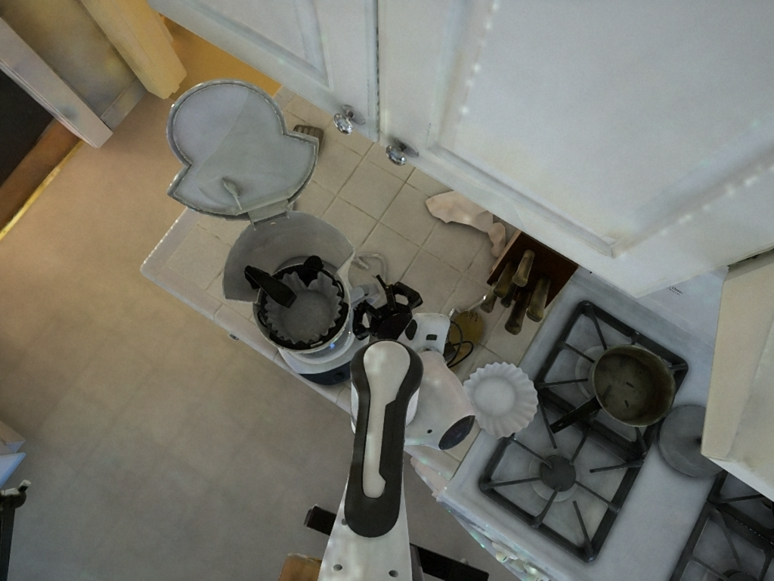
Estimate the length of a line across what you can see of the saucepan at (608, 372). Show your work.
Real size ≈ 13.3 cm
Opposite edges: (607, 348), (612, 418)
Size in pixels = sqrt((612 - 607)^2 + (418 - 348)^2) = 70 px
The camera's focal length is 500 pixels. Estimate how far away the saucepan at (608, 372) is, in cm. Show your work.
Depth = focal length * real size / size in pixels = 500 * 13.3 / 70 = 95.0 cm
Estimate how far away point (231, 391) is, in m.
1.930
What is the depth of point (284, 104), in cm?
117.9
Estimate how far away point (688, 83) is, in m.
0.313
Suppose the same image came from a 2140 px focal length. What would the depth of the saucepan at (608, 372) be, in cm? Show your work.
Depth = focal length * real size / size in pixels = 2140 * 13.3 / 70 = 406.6 cm
